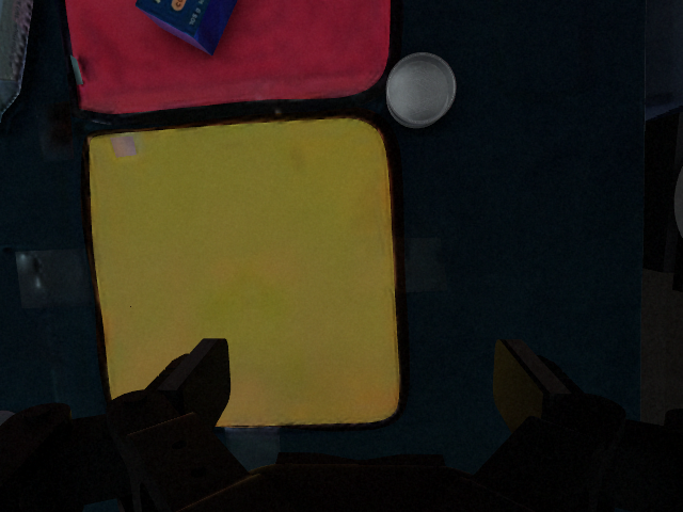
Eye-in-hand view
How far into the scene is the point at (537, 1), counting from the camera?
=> The point at (537, 1) lies at roughly 38.5 centimetres from the camera.
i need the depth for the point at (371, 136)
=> The point at (371, 136) has a depth from the camera of 40.2 centimetres.
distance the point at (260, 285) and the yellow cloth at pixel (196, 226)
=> Measured in 3D, the distance from the point at (260, 285) to the yellow cloth at pixel (196, 226) is 8.1 centimetres.
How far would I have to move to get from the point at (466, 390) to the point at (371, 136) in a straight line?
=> The actual distance between the point at (466, 390) and the point at (371, 136) is close to 25.2 centimetres.
